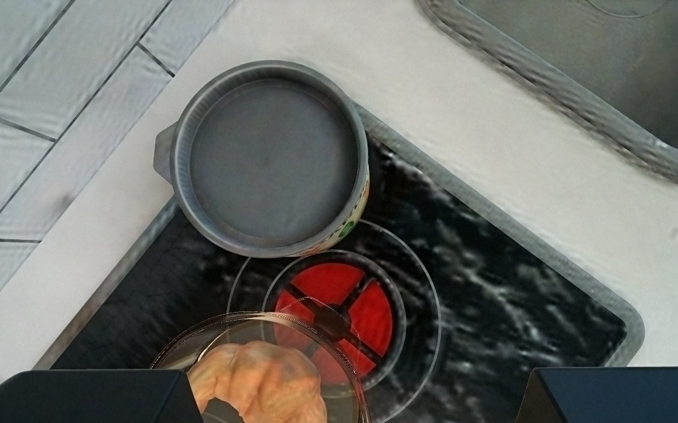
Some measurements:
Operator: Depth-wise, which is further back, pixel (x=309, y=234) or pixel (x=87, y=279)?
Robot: Pixel (x=87, y=279).
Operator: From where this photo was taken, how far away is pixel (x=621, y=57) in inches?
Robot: 11 inches.
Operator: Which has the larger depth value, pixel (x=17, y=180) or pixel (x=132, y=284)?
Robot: Pixel (x=132, y=284).
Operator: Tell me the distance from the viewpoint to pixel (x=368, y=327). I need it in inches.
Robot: 8 inches.
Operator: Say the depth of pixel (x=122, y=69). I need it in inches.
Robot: 8 inches.
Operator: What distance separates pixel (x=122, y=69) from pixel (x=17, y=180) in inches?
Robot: 2 inches.
